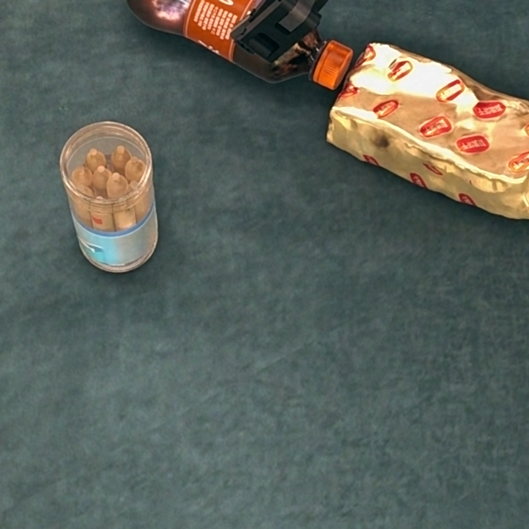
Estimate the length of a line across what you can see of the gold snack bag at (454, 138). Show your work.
Real span ≈ 8.0 cm
Opposite edges: (432, 190), (479, 83)
Span in the image = √((479 - 432)² + (190 - 83)²) = 117 px
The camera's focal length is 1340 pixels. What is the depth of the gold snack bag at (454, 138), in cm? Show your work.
Depth = focal length × real span / span in the image = 1340 × 8.0 / 117 = 91.6 cm
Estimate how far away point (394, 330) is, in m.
0.892
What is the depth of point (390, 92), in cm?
92.2
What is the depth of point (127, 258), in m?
0.872
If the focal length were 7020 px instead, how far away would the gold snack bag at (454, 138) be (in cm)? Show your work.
Depth = focal length × real span / span in the image = 7020 × 8.0 / 117 = 480.0 cm
